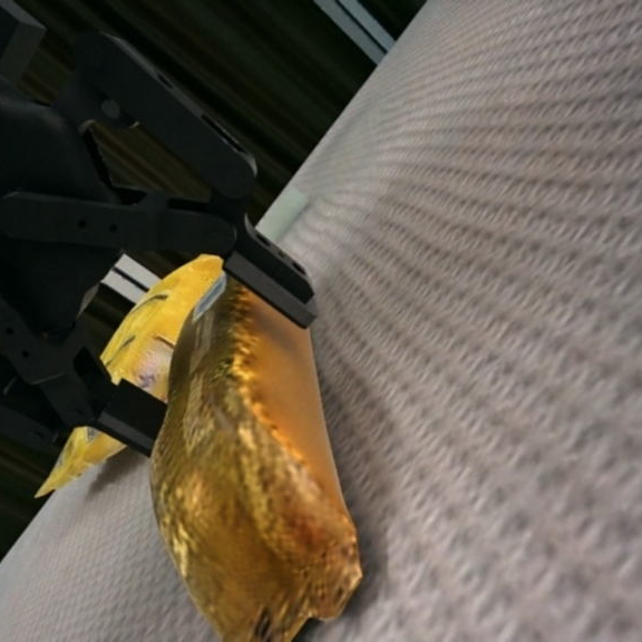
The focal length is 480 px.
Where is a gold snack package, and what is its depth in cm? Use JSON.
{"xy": [266, 430], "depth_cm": 12.7}
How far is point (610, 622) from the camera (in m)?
0.071
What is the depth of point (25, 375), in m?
0.163
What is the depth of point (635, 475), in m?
0.081
